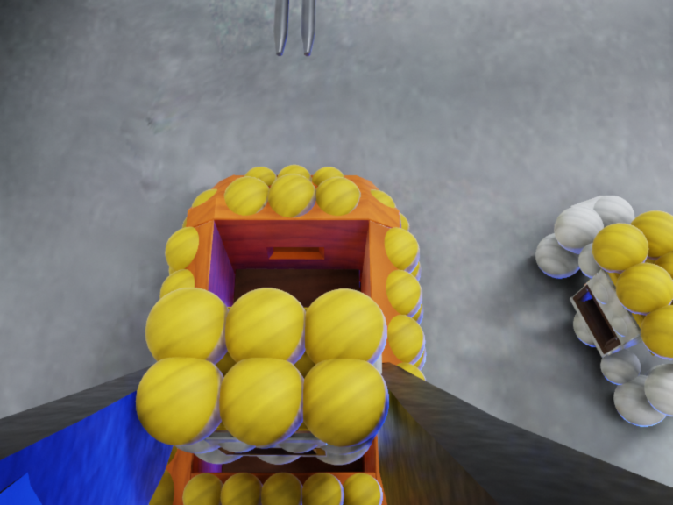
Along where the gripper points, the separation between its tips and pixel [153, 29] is 16.3 cm.
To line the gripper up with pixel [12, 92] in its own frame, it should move 11.3 cm to the left and 3.8 cm up.
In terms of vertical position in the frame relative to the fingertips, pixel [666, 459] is further down.
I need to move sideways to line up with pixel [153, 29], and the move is 6.3 cm to the left.
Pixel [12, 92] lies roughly 18.4 cm from the fingertips.
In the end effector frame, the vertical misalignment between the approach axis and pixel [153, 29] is 6.1 cm up.
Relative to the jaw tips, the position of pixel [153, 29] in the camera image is higher.
